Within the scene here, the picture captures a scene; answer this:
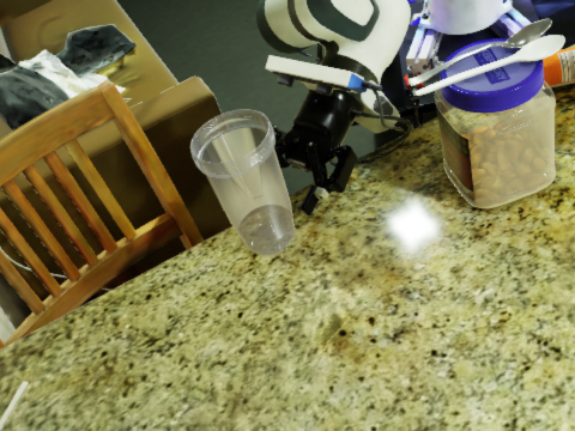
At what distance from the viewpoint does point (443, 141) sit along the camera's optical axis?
2.960ft

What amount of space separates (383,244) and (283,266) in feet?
0.438

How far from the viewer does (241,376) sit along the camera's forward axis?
812 millimetres

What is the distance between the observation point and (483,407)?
71.2 cm

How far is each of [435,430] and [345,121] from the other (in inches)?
16.76

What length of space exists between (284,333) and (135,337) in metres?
0.202

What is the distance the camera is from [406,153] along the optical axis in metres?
1.012

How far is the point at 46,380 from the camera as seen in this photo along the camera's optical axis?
2.898ft

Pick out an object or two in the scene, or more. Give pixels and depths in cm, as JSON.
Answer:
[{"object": "transparent container", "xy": [242, 187], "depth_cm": 83.0}, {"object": "metal spoon", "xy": [522, 36], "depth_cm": 83.3}, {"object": "clear jar", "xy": [510, 152], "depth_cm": 83.3}, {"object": "thin white stick", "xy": [22, 388], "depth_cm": 87.7}]

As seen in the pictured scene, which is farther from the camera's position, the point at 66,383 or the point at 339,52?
the point at 339,52

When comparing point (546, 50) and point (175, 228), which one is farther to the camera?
point (175, 228)

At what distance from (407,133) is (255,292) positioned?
0.970 feet

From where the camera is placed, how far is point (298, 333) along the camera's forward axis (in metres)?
0.835

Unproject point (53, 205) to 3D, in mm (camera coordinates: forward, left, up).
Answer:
(1284, 439, 19)

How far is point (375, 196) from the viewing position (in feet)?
3.168

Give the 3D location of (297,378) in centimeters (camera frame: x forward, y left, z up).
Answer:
(79.0, -1.1, -18.5)

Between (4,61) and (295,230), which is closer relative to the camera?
(295,230)

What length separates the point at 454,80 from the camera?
2.651ft
